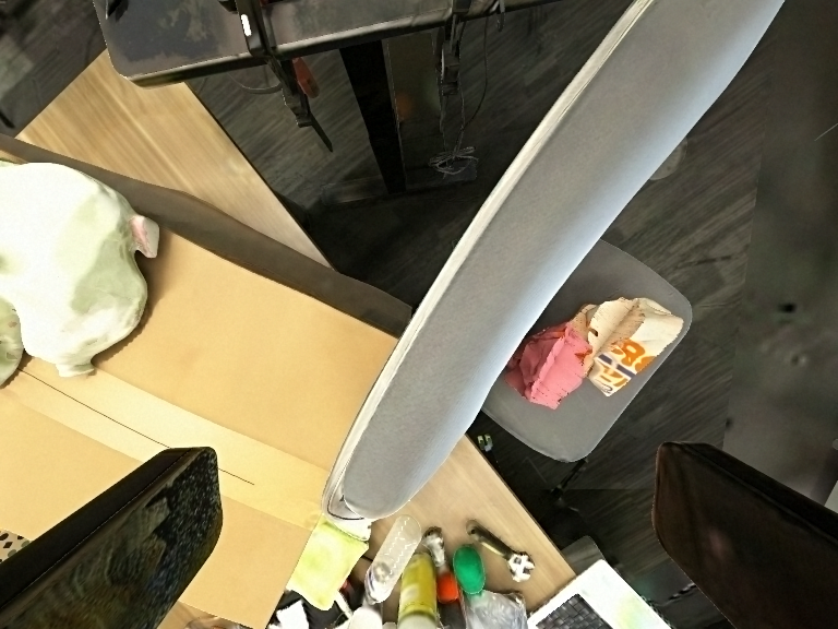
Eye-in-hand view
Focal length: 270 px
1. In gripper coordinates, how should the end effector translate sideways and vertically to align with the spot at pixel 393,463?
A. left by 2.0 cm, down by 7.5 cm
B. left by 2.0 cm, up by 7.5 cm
A
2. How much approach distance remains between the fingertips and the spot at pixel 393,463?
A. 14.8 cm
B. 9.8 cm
B
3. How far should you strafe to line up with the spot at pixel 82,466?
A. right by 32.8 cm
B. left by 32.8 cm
B
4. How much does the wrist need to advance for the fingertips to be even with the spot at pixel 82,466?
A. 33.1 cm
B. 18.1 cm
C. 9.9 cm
B
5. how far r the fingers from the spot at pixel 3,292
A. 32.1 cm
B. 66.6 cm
A
